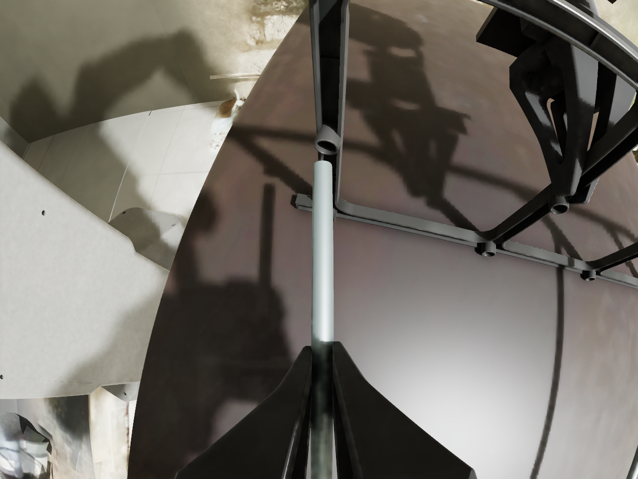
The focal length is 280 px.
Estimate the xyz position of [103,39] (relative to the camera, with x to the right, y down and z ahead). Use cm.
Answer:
(-96.5, -89.6, 78.4)

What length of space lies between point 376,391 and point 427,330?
13.2cm

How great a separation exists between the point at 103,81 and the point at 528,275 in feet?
5.727

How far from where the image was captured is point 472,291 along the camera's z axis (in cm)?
18.7

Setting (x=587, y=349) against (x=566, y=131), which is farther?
(x=587, y=349)

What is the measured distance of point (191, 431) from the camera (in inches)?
6.13

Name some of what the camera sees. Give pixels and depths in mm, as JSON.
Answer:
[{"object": "pale grey rod", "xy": [320, 258], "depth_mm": 109}]

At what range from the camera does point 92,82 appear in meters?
1.000

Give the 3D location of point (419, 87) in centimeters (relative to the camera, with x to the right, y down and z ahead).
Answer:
(10.9, -16.4, 26.3)

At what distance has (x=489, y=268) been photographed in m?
0.193

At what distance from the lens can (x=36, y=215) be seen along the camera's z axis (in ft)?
0.447

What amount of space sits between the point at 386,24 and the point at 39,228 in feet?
1.525

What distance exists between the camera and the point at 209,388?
168mm

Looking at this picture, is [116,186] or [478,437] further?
[116,186]

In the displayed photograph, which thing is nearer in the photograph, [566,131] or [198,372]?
[566,131]

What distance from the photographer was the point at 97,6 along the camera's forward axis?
62.1 centimetres

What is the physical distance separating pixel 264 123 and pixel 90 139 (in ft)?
5.635

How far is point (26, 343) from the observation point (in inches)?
5.06
